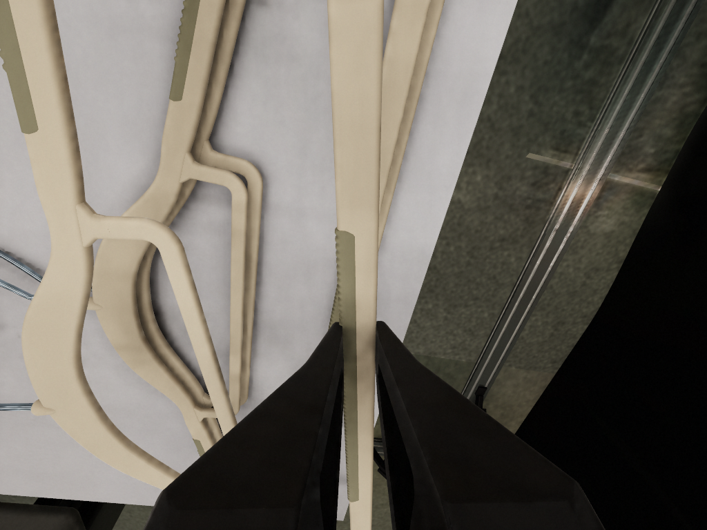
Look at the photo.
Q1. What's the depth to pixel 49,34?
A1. The depth at pixel 49,34 is 0.069 m.

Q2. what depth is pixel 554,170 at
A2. Pixel 554,170 appears at a camera distance of 0.785 m.

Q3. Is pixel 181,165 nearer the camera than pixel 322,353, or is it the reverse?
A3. Looking at pixel 181,165 and pixel 322,353, the camera sits closer to pixel 322,353.

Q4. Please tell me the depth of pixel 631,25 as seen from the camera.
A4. Pixel 631,25 lies at roughly 0.651 m from the camera.

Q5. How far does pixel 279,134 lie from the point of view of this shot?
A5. Seen from the camera, pixel 279,134 lies at a depth of 0.136 m.

